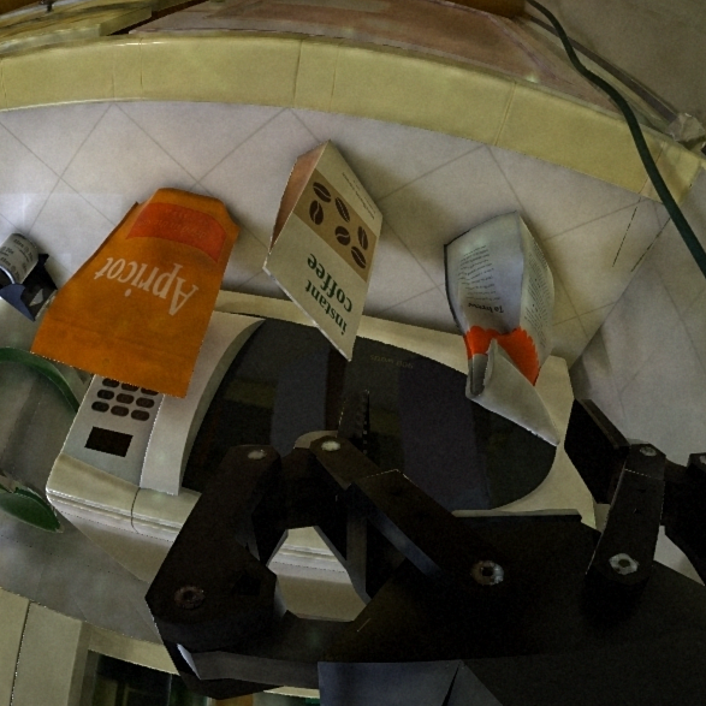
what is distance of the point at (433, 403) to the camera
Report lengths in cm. 39.2 centimetres.
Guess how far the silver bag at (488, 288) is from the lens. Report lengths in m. 0.342 metres.
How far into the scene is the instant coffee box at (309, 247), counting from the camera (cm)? 27.2 centimetres.
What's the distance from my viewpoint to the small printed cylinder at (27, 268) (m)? 0.425 metres.
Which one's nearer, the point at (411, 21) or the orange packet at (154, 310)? The orange packet at (154, 310).
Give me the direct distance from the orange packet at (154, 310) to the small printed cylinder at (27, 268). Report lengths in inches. 10.0 inches.
